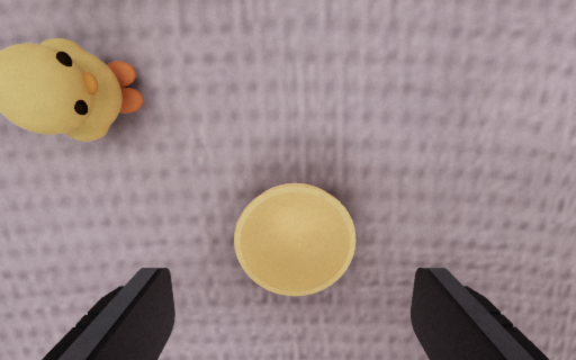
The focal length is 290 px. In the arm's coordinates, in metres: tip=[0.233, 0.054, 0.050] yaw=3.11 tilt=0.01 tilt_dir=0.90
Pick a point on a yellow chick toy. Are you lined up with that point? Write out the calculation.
Yellow chick toy: pixel (30, 78)
Spot straight below the gripper: (291, 228)
Gap right in the picture: about -0.074 m
Gap up in the picture: about 0.063 m
Picture right, in the arm's axes = (cos(yaw), sin(yaw)) = (cos(3.11), sin(3.11)) = (-1.000, 0.032)
Picture up, in the arm's axes = (-sin(yaw), cos(yaw)) = (-0.032, -1.000)
Move = gap right * picture right + gap up * picture up = -0.074 * (-1.000, 0.032) + 0.063 * (-0.032, -1.000) = (0.072, -0.065) m
New position = tip + move = (0.233, 0.054) + (0.072, -0.065) = (0.305, -0.011) m
Length of the move = sqrt(0.072^2 + (-0.065)^2) = 0.097 m
Lined up (within 0.02 m)? 0.097 >= 0.02, so no
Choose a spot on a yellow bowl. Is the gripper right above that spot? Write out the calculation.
Yellow bowl: pixel (298, 233)
Spot straight below the gripper: (291, 228)
Gap right in the picture: about 0.003 m
Gap up in the picture: about -0.003 m
Picture right, in the arm's axes = (cos(yaw), sin(yaw)) = (cos(3.11), sin(3.11)) = (-1.000, 0.032)
Picture up, in the arm's axes = (-sin(yaw), cos(yaw)) = (-0.032, -1.000)
Move = gap right * picture right + gap up * picture up = 0.003 * (-1.000, 0.032) + (-0.003) * (-0.032, -1.000) = (-0.003, 0.003) m
New position = tip + move = (0.233, 0.054) + (-0.003, 0.003) = (0.230, 0.057) m
Length of the move = sqrt((-0.003)^2 + 0.003^2) = 0.004 m
Lined up (within 0.02 m)? 0.004 < 0.02, so yes
